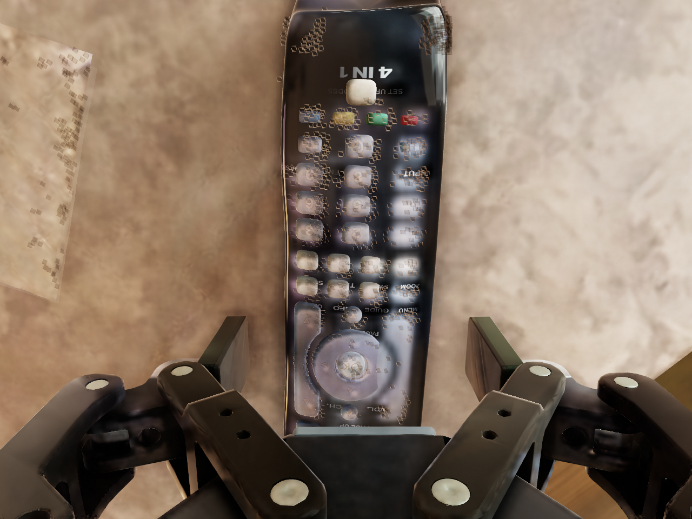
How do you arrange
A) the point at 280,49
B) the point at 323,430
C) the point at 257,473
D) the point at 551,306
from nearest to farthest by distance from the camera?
the point at 257,473 < the point at 323,430 < the point at 280,49 < the point at 551,306

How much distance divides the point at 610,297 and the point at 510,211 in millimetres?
50

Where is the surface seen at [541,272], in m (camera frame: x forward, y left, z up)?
(0.184, -0.070, -0.005)

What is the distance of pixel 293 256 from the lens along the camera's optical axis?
0.520 feet

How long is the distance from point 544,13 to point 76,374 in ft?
0.671

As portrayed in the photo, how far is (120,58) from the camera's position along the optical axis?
16.4 centimetres

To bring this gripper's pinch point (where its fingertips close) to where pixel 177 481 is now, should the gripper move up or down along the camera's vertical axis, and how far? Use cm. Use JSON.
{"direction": "down", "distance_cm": 2.8}

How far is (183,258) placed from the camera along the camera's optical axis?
182mm

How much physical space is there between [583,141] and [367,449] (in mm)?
127

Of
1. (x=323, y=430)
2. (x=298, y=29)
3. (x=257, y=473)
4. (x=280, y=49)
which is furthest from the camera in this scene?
(x=280, y=49)

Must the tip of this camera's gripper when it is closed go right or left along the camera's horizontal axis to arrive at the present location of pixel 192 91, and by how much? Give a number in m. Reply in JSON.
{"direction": "left", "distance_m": 0.054}

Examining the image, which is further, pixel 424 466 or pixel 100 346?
pixel 100 346

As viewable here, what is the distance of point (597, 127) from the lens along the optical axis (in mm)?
171

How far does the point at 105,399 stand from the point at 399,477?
0.225 ft

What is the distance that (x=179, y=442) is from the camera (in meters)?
0.128

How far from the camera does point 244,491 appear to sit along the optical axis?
0.083 metres

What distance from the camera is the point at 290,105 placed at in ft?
0.470

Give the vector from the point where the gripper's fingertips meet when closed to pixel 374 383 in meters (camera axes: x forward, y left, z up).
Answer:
(-0.016, -0.005, -0.014)

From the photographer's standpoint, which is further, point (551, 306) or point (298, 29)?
point (551, 306)

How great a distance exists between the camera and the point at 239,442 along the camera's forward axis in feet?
0.309

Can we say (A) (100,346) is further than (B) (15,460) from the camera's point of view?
Yes

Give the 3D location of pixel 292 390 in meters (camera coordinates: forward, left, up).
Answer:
(0.174, 0.018, -0.044)

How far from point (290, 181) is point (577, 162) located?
3.82 inches

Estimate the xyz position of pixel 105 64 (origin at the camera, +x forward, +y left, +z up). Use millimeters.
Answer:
(165, 77, 62)

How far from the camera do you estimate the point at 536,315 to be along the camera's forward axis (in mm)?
188

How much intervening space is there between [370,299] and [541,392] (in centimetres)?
5.7

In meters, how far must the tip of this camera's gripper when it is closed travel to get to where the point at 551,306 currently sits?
0.071
